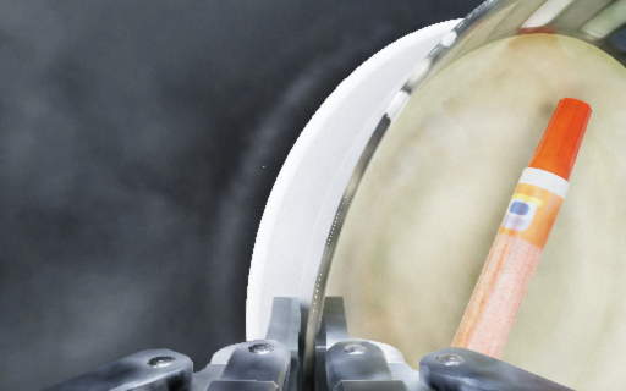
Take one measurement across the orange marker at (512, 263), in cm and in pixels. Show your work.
True span: about 1.6 cm
Edge pixels: (489, 254), (534, 273)
Span in the image = sqrt((534 - 489)^2 + (273 - 254)^2) = 49 px
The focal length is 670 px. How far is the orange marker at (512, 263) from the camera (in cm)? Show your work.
Depth = focal length * true span / span in the image = 670 * 1.6 / 49 = 21.9 cm
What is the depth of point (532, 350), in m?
0.261
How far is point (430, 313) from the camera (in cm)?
23.4
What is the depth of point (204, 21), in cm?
19.3
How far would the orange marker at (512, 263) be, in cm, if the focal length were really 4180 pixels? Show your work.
Depth = focal length * true span / span in the image = 4180 * 1.6 / 49 = 136.5 cm
